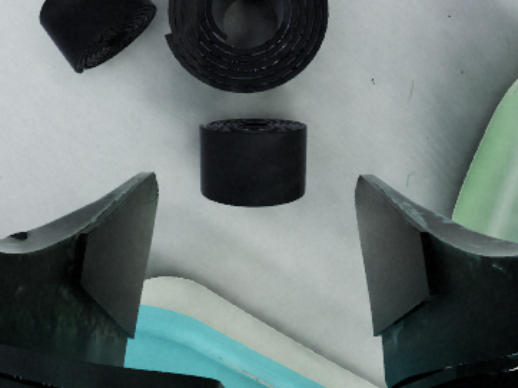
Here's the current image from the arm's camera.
(1) In this image, is the black roll at (269, 168) narrower than 5 in? (Y/N)
Solution: Y
